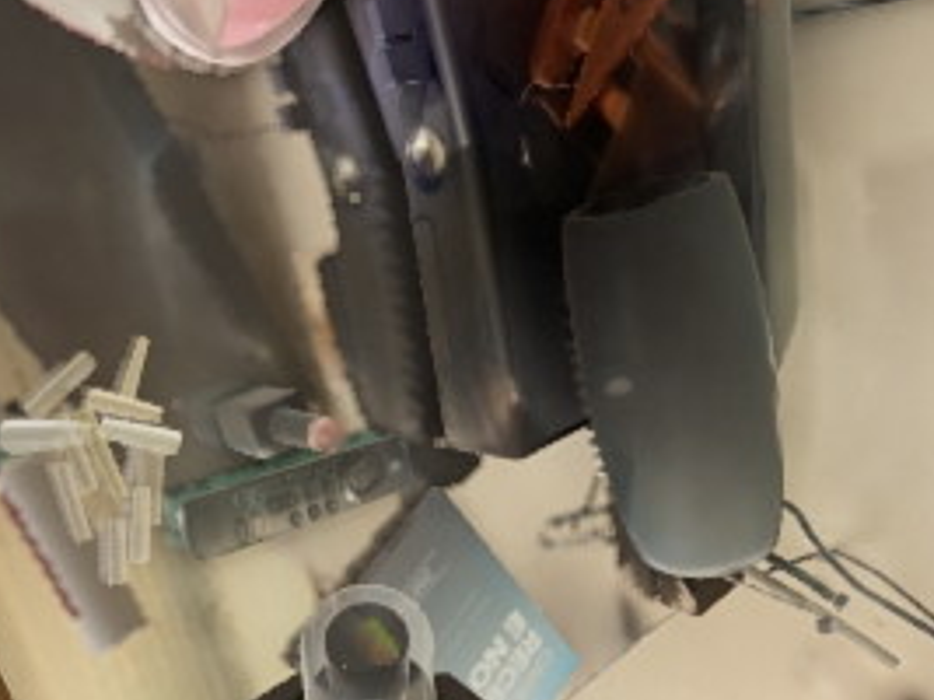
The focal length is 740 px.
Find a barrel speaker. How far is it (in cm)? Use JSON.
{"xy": [655, 362], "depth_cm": 36.3}
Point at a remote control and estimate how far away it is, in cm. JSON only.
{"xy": [327, 495], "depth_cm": 41.9}
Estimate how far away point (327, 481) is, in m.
0.42
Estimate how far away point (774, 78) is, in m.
0.40
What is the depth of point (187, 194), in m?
0.37
